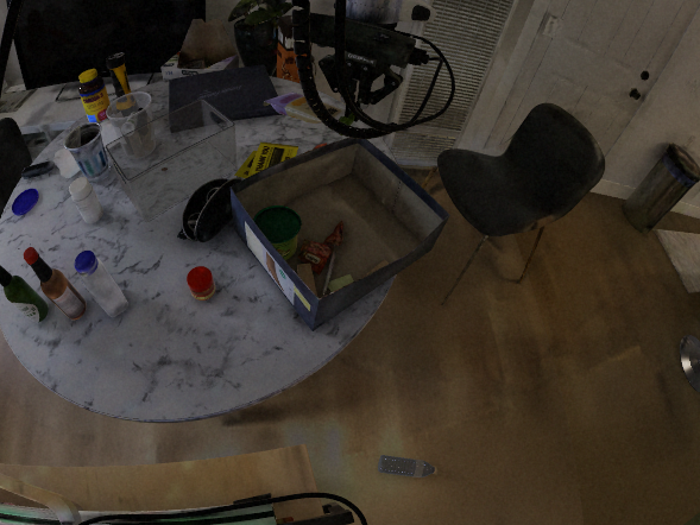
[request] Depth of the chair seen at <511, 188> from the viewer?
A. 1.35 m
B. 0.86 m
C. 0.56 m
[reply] A.
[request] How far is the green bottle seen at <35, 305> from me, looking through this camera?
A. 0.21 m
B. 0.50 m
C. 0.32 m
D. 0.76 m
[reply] B.
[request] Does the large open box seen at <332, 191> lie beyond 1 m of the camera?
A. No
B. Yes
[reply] A.
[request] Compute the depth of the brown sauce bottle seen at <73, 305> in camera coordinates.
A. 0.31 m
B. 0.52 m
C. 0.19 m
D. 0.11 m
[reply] B.
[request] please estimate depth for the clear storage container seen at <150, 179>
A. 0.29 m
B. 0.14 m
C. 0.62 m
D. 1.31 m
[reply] C.
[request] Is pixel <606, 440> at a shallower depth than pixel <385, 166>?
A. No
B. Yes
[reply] A.
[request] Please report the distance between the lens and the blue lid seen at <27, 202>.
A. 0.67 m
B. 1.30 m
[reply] A.
